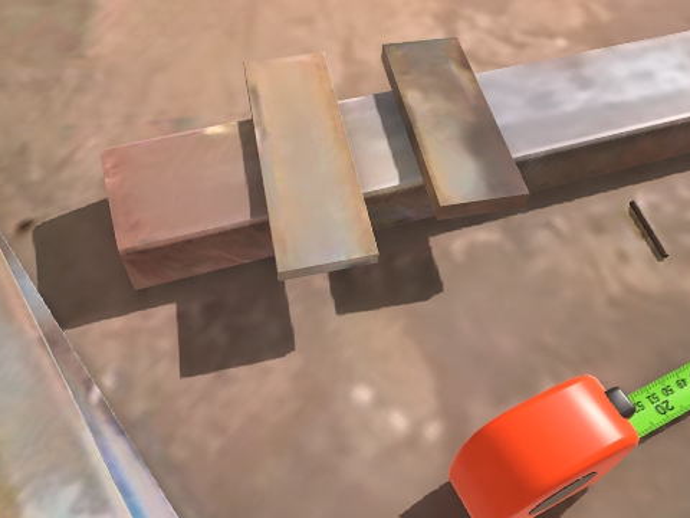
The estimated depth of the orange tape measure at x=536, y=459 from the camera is 0.25 m.
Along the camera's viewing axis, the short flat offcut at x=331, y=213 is 0.34 m out.
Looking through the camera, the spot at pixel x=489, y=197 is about 0.35 m away.
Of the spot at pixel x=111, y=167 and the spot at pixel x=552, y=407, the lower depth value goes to the spot at pixel x=552, y=407.
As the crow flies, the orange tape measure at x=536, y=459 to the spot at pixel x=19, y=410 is 0.24 m.
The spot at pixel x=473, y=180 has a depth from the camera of 0.35 m.
